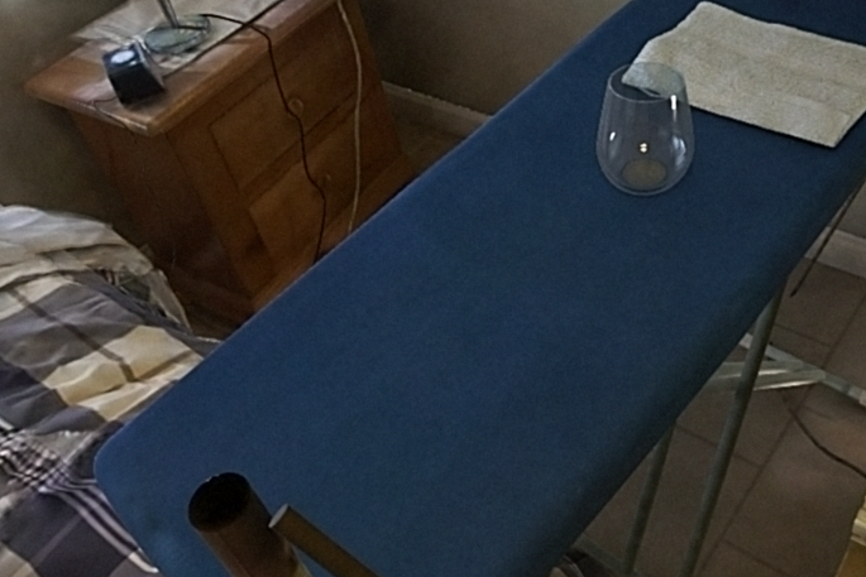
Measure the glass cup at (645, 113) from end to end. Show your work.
Actual size ≈ 12.1 cm
Opposite edges: (645, 62), (645, 194)
Size in pixels = 194 − 62 = 132 px
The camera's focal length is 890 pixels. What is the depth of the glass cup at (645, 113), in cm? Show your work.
Depth = focal length × actual size / size in pixels = 890 × 12.1 / 132 = 81.6 cm
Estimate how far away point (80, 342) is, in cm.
110.7
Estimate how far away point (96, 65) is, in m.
1.737
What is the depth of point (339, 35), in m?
1.921
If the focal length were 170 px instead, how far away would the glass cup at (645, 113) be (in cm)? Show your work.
Depth = focal length × actual size / size in pixels = 170 × 12.1 / 132 = 15.6 cm
